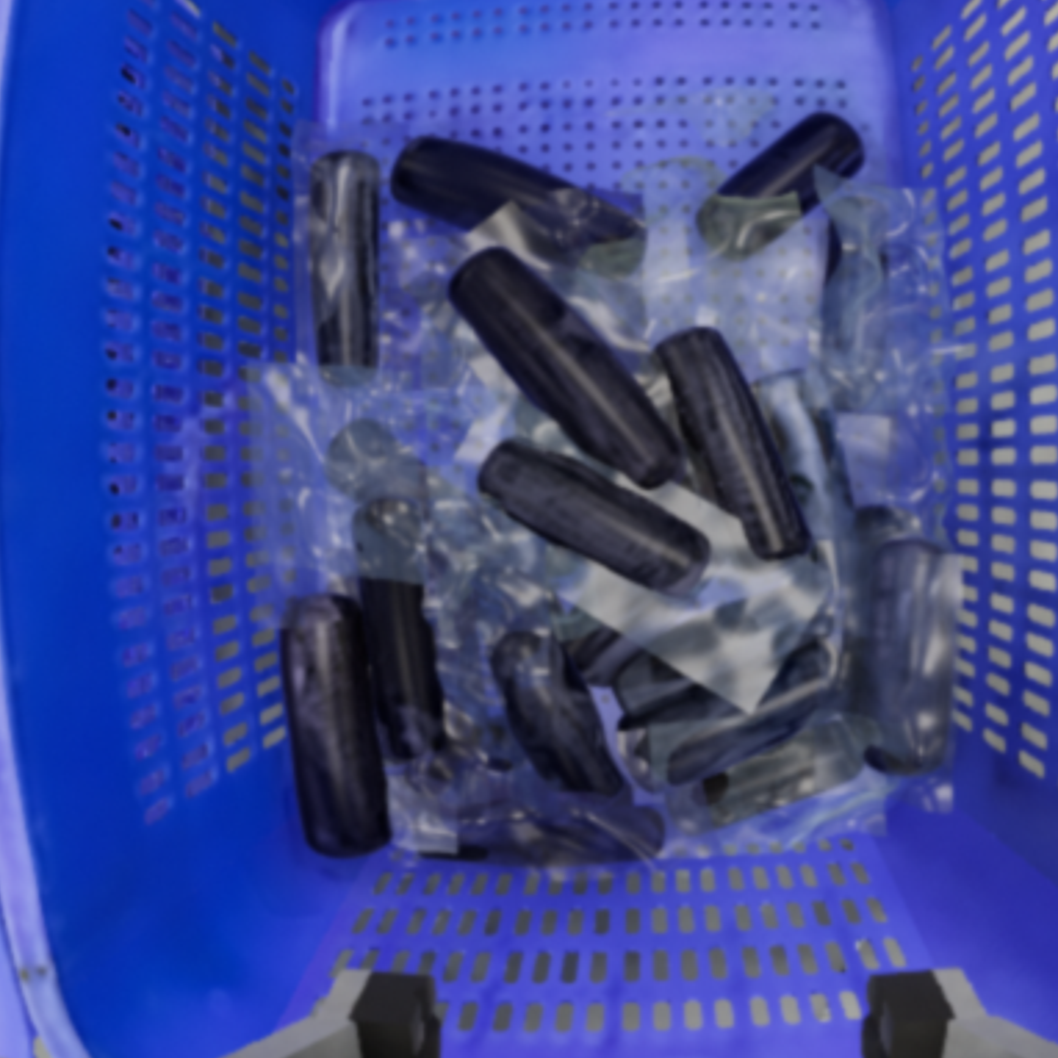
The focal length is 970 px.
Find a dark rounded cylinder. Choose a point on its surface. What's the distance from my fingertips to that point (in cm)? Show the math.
Where the fingertips would meet: at (651, 1010), depth ≈ 14.8 cm
Dark rounded cylinder: at (530, 319), depth ≈ 44.9 cm
Ahead = object depth - fingertip depth = 44.9 - 14.8 = 30.1 cm
Right of the fingertips ≈ -5.7 cm
Down from the fingertips ≈ -21.7 cm
Total distance = √(ahead² + right² + down²) = √(30.1² + (-5.7)² + (-21.7)²) = 37.5 cm
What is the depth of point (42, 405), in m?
0.29
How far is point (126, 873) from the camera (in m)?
0.34
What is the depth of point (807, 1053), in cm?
35.6
